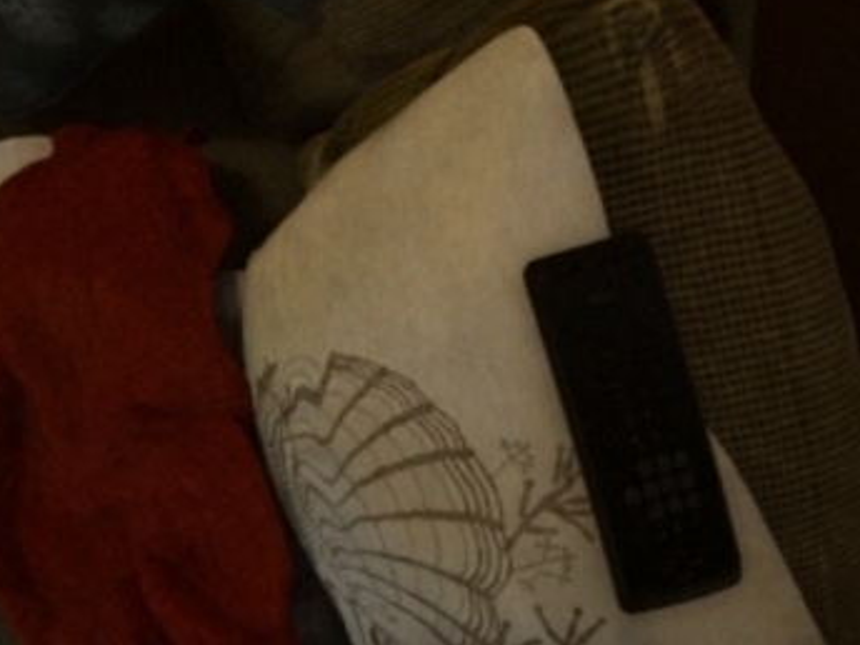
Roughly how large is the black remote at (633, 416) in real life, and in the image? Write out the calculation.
Physical span ~ 15.5 cm
Endpoints: (583, 245), (687, 602)
Span in pixels = sqrt((687 - 583)**2 + (602 - 245)**2) = 372 px
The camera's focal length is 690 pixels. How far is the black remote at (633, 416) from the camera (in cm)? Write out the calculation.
Depth = focal length * physical span / span in pixels = 690 * 15.5 / 372 = 28.8 cm
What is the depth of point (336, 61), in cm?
52.4
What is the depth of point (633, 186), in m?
0.327
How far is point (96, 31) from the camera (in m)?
0.495
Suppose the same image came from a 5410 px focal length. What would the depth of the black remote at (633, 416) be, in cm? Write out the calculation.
Depth = focal length * physical span / span in pixels = 5410 * 15.5 / 372 = 225.4 cm
